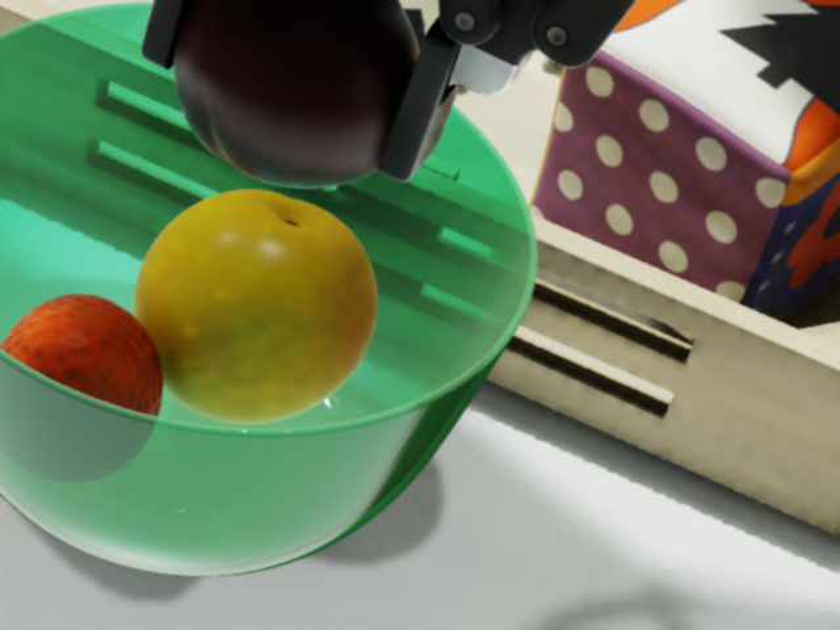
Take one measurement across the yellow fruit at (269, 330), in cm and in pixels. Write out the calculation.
Actual size ≈ 5.9 cm
Edges: (212, 195), (303, 411)
Apparent size = sqrt((303 - 212)^2 + (411 - 195)^2) = 234 px
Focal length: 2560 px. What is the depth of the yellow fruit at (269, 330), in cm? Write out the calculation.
Distance = focal length * actual size / apparent size = 2560 * 5.9 / 234 = 64.5 cm
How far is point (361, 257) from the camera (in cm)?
64.3
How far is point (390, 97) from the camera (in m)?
0.534
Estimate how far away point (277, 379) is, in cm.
63.0
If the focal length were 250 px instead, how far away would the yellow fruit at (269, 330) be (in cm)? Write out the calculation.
Distance = focal length * actual size / apparent size = 250 * 5.9 / 234 = 6.3 cm
